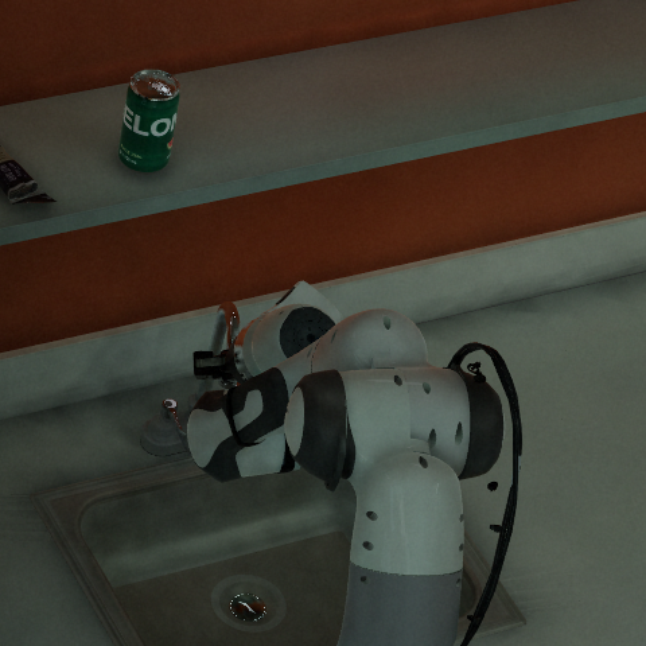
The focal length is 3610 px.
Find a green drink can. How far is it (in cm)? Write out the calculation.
Location: (144, 111)
Edges: (140, 173), (157, 70)
Size in pixels = √((157 − 140)² + (173 − 70)²) = 104 px
Real size ≈ 11.4 cm
Depth = focal length × real size ÷ size in pixels = 3610 × 11.4 ÷ 104 = 395.7 cm
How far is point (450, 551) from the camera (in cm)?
347.6
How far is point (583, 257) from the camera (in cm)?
465.9
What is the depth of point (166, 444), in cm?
432.1
